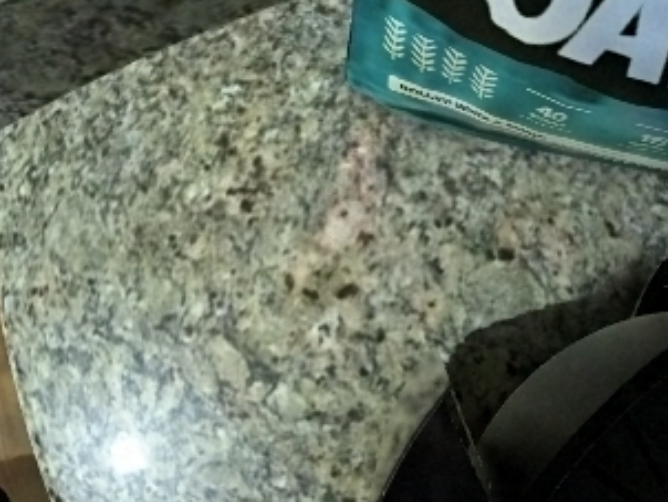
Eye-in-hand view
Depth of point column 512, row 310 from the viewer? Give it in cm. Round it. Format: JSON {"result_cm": 28}
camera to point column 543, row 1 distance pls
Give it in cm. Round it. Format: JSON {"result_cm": 16}
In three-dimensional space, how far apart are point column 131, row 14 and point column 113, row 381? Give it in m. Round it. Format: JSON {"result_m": 0.21}
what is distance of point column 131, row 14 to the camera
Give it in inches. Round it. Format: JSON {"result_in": 11}
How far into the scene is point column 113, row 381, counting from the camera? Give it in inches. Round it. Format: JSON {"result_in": 12}
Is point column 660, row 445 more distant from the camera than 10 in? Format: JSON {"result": false}
